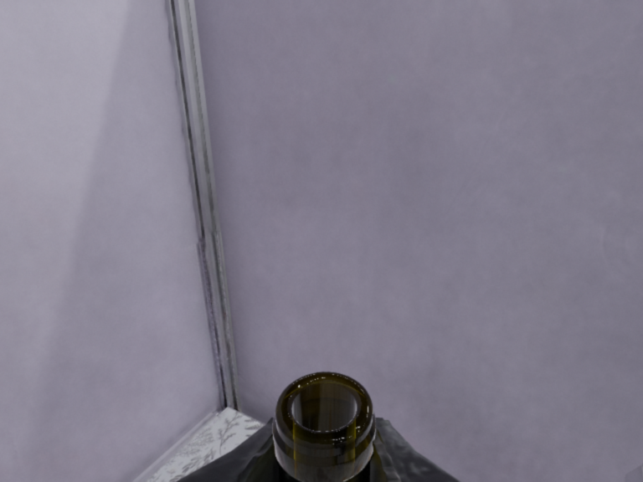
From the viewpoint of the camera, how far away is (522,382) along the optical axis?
47.5 centimetres

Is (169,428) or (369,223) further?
(169,428)

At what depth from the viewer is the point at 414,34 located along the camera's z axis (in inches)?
16.57

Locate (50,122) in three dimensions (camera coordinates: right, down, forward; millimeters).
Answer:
(-329, -145, 470)

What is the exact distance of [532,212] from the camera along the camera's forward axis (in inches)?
16.08

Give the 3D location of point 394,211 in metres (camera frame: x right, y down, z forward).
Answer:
(0.103, -0.041, 0.501)

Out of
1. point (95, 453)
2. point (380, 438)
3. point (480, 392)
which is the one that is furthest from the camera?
point (95, 453)

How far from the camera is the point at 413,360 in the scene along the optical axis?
55.8cm

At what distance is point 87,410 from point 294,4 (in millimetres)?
653

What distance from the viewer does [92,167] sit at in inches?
20.43

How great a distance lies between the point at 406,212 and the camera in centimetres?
49.2

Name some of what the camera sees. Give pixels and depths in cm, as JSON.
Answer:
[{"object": "dark wine bottle", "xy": [321, 433], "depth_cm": 9.2}]

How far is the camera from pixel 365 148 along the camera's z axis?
19.54 inches

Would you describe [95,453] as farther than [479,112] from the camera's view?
Yes

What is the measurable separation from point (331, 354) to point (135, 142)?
0.462m

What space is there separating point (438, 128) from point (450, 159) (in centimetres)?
4.1

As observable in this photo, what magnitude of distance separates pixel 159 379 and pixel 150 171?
36.6 centimetres

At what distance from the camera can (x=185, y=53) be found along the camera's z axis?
56.8 centimetres
